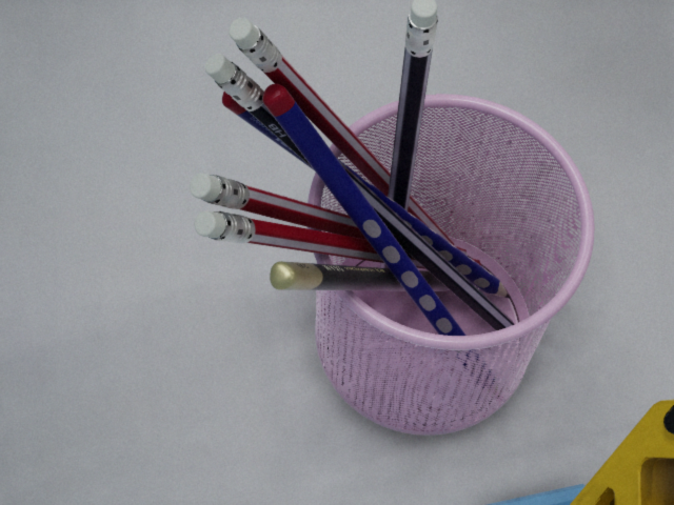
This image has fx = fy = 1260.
**Question:** Along the viewing direction, how far away is the pink mesh pen holder at column 389, row 330?
**Answer:** 0.367m

**Question:** Please tell me the depth of pixel column 232, row 471 as seen from the camera.
**Answer:** 0.445m

**Question:** The red striped pencil at column 313, row 240 is how far from the camera?
**Answer:** 0.358m

**Question:** Can you tell if the dark striped pencil at column 418, row 77 is more than 0.64m away from the camera?
**Answer:** no

**Question:** Which is the more distant of pixel column 633, row 395 and pixel column 517, row 117?
**Answer:** pixel column 633, row 395

**Question:** In terms of depth, which comes first from the camera: the blue dotted pencil at column 323, row 168 or pixel column 67, row 340?
**Answer:** the blue dotted pencil at column 323, row 168

